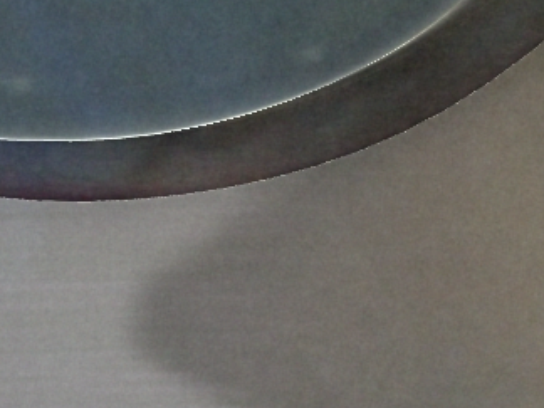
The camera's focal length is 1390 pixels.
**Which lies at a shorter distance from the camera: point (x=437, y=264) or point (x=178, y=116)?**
point (x=178, y=116)

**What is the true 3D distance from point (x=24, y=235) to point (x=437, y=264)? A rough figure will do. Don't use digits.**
six centimetres

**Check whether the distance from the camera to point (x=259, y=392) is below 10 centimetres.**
nope

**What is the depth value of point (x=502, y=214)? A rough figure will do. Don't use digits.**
eighteen centimetres

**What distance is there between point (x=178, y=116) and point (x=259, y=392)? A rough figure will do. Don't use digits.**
six centimetres

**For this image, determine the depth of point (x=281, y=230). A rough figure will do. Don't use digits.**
eighteen centimetres

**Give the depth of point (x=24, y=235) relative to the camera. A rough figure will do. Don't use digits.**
eighteen centimetres

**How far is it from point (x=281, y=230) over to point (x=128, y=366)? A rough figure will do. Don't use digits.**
three centimetres

